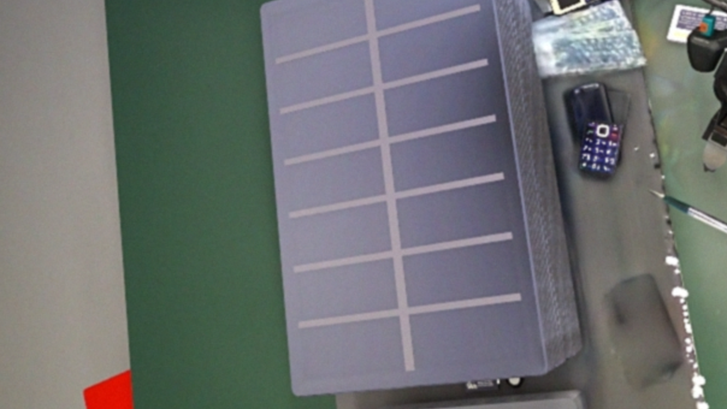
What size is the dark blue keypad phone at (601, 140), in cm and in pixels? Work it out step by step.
True size ≈ 7.6 cm
Edges: (595, 175), (605, 121)
Size in pixels = √((605 − 595)² + (175 − 121)²) = 55 px
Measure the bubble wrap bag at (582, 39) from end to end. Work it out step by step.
True size ≈ 14.5 cm
Edges: (533, 48), (634, 30)
Size in pixels = √((634 − 533)² + (48 − 30)²) = 103 px
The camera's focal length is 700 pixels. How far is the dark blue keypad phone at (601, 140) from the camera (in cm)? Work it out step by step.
Distance from the camera = focal length × true size ÷ size in pixels = 700 × 7.6 ÷ 55 = 96.7 cm
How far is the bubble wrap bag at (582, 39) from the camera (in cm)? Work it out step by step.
Distance from the camera = focal length × true size ÷ size in pixels = 700 × 14.5 ÷ 103 = 98.5 cm
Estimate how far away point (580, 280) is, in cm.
98.3
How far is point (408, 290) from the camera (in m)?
0.836
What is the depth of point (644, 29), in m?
1.022
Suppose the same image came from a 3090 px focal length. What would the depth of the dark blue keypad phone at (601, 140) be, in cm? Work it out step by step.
Distance from the camera = focal length × true size ÷ size in pixels = 3090 × 7.6 ÷ 55 = 427.0 cm
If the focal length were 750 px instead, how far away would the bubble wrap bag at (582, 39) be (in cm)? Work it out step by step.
Distance from the camera = focal length × true size ÷ size in pixels = 750 × 14.5 ÷ 103 = 105.6 cm
